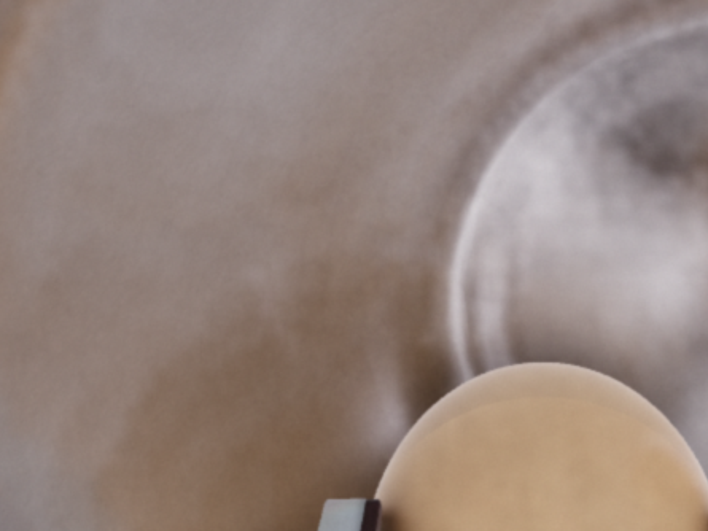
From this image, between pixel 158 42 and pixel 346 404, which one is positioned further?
pixel 346 404

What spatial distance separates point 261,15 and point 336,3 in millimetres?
12

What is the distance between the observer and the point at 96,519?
0.130 meters

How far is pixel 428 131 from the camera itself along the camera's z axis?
15.6cm

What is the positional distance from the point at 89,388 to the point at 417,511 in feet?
0.125

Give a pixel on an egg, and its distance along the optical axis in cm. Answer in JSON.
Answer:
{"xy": [562, 528], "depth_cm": 11.6}

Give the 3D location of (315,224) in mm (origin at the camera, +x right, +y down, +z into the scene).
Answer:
(-5, -6, 153)

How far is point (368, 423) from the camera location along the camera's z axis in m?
0.166

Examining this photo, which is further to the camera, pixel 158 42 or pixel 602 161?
pixel 602 161

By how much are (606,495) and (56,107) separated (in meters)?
0.068

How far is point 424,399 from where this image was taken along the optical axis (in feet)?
0.559

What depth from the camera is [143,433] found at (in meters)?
0.136

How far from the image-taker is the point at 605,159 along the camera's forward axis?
158 mm

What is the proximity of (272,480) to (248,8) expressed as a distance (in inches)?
2.60

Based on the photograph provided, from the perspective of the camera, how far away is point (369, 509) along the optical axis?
0.422ft

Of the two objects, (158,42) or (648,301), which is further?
(648,301)

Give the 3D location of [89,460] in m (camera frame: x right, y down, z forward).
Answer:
(-0.029, 0.021, 0.128)

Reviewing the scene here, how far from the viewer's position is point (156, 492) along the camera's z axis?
13.9 cm
